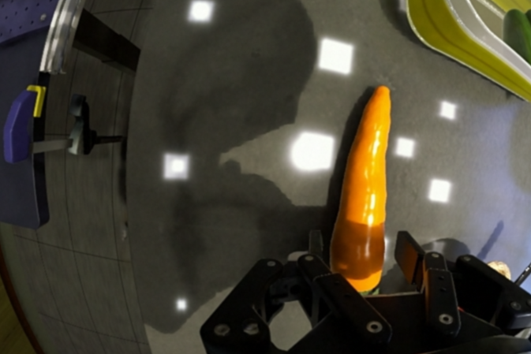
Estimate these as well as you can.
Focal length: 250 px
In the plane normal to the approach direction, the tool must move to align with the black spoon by 200 millimeters right and 56 millimeters down.
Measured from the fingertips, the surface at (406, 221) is 54 millimeters away.
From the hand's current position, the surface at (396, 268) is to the right.
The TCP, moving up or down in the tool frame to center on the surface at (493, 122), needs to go 96 millimeters up.
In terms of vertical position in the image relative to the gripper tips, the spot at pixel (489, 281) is further down.
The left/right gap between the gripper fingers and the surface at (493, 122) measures 154 millimeters right.
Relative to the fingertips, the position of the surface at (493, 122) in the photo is higher.
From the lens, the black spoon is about 180 millimeters away.
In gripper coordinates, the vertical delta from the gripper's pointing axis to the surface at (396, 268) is 40 millimeters down.
